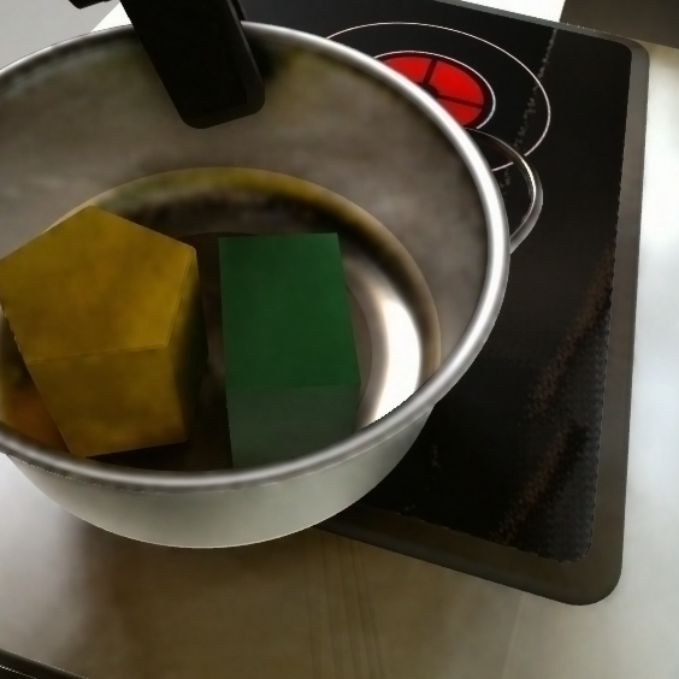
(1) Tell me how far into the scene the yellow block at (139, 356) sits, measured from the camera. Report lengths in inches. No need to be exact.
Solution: Approx. 6 in.
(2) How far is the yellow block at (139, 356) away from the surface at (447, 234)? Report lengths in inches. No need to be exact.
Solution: Approx. 3 in.
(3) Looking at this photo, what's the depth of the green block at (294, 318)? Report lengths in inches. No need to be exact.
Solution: Approx. 6 in.
